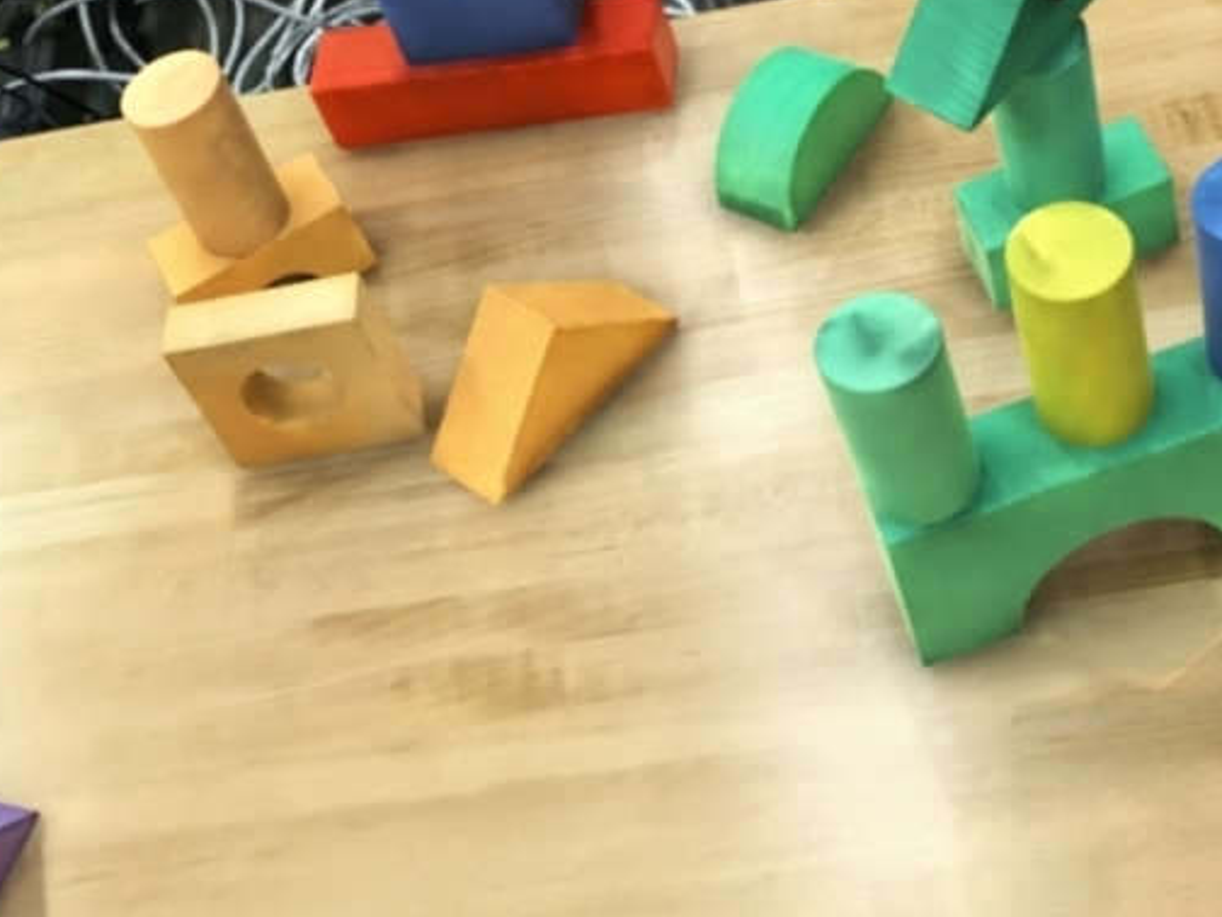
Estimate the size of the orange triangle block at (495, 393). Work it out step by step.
Physical span ≈ 9.9 cm
Edge pixels: (431, 460), (607, 279)
Span in pixels = √((607 − 431)² + (460 − 279)²) = 252 px
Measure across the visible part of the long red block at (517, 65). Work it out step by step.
Physical span ≈ 15.5 cm
Edge pixels: (310, 92), (676, 46)
Span in pixels = √((676 − 310)² + (92 − 46)²) = 369 px
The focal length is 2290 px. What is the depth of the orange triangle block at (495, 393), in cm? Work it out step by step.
Depth = focal length × physical span ÷ span in pixels = 2290 × 9.9 ÷ 252 = 90.0 cm
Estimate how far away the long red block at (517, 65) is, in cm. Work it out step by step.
Depth = focal length × physical span ÷ span in pixels = 2290 × 15.5 ÷ 369 = 96.2 cm
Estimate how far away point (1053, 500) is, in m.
0.721
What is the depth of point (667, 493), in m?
0.840
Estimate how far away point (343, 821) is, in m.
0.778
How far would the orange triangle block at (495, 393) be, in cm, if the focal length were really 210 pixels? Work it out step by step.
Depth = focal length × physical span ÷ span in pixels = 210 × 9.9 ÷ 252 = 8.2 cm
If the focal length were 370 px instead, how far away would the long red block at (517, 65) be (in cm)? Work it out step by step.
Depth = focal length × physical span ÷ span in pixels = 370 × 15.5 ÷ 369 = 15.5 cm
